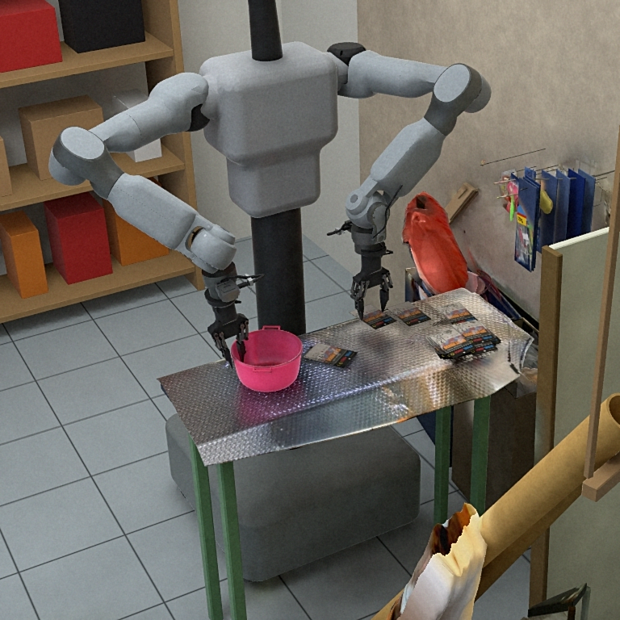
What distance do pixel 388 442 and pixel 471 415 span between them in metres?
0.248

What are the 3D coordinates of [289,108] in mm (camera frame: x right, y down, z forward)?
(-49, -476, 2702)

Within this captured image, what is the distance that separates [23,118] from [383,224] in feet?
6.614

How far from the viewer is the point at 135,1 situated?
4.122 metres

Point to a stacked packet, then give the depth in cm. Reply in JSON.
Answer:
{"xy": [457, 345], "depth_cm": 274.1}

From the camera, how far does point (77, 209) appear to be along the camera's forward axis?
4.381 metres

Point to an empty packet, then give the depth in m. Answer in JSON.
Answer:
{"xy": [374, 319], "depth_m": 2.837}

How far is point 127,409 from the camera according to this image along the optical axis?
388.6 cm

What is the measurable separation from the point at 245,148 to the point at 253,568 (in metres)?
1.121

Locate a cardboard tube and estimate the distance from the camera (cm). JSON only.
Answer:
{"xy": [569, 454], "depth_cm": 198.9}

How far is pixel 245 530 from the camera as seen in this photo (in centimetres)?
297.3

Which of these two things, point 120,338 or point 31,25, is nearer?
point 31,25

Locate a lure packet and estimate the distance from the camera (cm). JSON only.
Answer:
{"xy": [528, 214], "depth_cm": 275.5}

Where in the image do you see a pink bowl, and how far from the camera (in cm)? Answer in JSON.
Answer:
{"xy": [291, 349], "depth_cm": 271.0}

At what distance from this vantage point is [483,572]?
95.58 inches

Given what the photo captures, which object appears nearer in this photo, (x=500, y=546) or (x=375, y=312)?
(x=500, y=546)

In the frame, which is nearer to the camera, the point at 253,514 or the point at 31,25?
the point at 253,514

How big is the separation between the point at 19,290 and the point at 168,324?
57.9 cm

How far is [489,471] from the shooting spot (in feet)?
10.548

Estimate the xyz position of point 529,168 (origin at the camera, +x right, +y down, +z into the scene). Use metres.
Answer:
(0.612, -0.394, 3.178)

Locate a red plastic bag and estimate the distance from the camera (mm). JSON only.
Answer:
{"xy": [425, 241], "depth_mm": 3347}

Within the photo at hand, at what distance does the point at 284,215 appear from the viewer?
2.870 metres

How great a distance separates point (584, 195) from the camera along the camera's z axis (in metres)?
2.801
